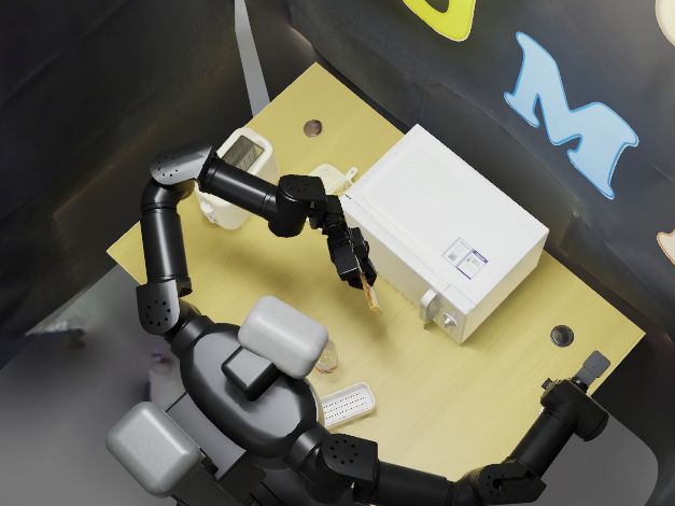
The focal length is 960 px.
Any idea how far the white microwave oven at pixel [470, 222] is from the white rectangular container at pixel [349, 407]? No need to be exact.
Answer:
0.6 metres
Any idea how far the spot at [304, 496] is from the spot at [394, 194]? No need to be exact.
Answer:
1.0 metres
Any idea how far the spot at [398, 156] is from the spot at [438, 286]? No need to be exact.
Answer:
0.4 metres
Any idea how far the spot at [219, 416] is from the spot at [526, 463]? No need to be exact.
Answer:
0.6 metres
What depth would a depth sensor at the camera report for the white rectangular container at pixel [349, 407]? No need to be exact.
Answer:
2.4 metres
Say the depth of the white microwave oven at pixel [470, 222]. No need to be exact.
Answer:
2.3 metres
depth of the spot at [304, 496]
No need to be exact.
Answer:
2.8 metres
